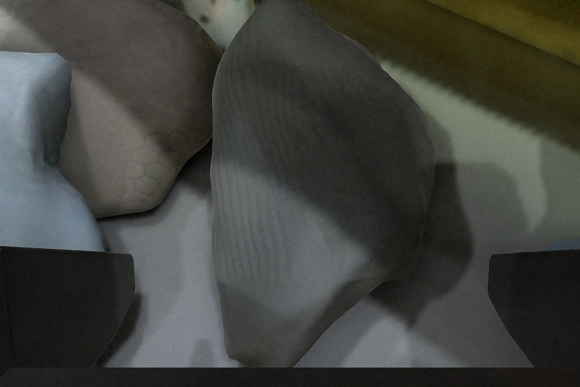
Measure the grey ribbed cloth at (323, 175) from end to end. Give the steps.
Physical size ≈ 9.7 cm
Edges: (323, 21), (323, 333)
Apparent size = 333 - 21 = 312 px
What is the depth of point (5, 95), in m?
0.16
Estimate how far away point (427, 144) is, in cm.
19.1
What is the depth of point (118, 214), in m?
0.20
